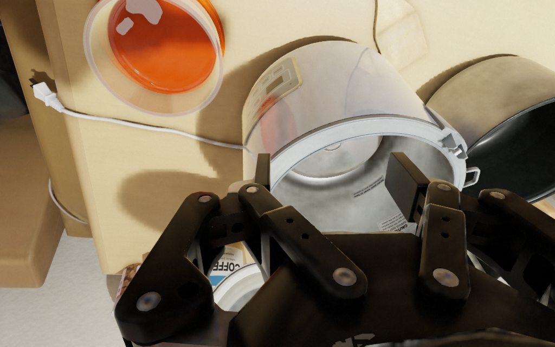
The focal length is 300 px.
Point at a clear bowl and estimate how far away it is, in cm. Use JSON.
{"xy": [164, 50], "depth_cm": 39.1}
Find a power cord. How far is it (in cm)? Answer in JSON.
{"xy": [48, 99], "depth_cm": 43.8}
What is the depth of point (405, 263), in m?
0.09
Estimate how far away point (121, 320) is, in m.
0.07
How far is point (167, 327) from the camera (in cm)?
7.2
